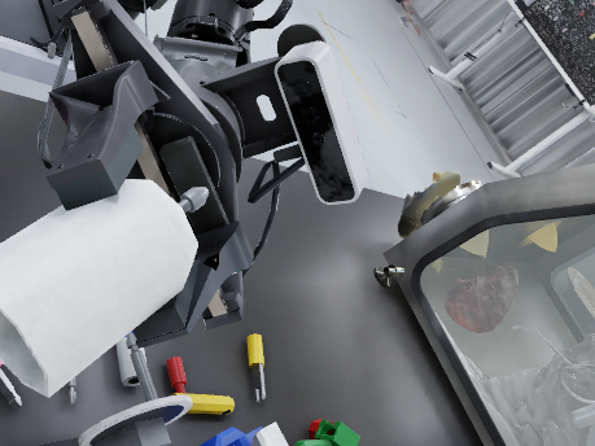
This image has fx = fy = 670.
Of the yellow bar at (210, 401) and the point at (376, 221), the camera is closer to the yellow bar at (210, 401).
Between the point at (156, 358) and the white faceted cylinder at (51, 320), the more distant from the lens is the point at (156, 358).
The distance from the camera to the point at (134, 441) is forty-six centimetres.
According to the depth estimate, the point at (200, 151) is thirty centimetres from the camera.
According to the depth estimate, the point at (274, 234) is ninety-seven centimetres from the camera.
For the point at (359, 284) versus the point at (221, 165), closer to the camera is the point at (221, 165).
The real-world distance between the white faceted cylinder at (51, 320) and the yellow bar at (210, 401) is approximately forty-nine centimetres.
